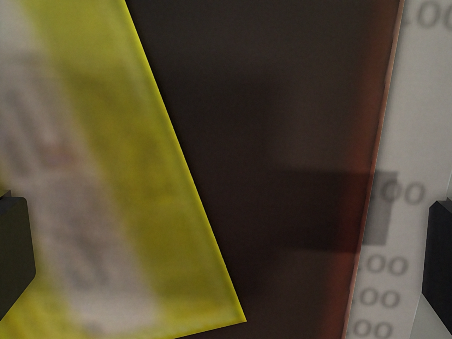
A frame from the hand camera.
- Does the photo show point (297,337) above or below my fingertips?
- In the photo, point (297,337) is below the fingertips.
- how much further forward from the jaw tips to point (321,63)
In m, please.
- Roughly 0.010 meters.
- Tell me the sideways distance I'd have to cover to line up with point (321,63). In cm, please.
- Roughly 1.5 centimeters to the right for point (321,63).
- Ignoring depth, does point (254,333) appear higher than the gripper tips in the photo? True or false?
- False.
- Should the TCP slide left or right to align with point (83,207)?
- Left.
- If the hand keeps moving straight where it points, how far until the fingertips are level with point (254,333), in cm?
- I'd say 1.2 centimeters.
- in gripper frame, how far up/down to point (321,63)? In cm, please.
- The gripper should go 2.7 centimeters up.
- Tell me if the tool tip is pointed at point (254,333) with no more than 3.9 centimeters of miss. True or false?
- true
